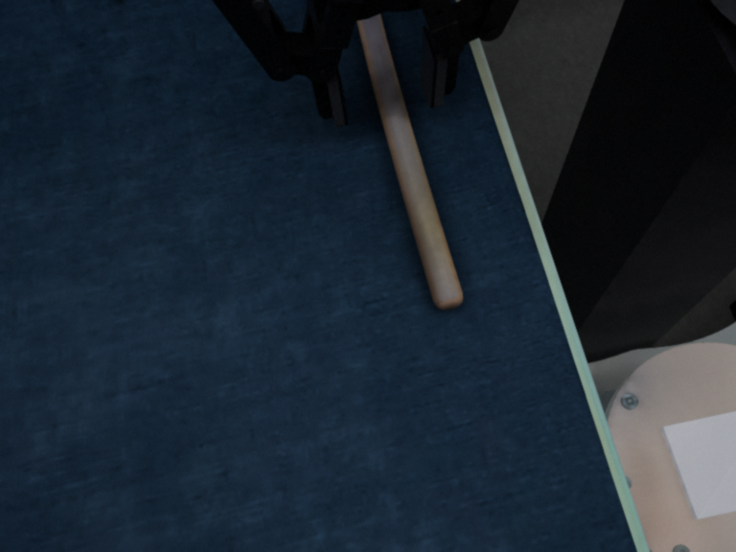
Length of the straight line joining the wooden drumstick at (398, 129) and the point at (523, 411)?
Around 6.2 in
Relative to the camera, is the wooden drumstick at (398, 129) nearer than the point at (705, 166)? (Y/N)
Y
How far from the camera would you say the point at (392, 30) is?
Around 15.5 in
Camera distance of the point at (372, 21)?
Around 15.0 in
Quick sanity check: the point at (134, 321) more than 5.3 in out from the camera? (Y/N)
Y
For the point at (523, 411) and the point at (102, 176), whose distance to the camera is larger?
The point at (102, 176)
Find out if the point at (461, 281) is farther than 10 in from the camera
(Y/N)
Y
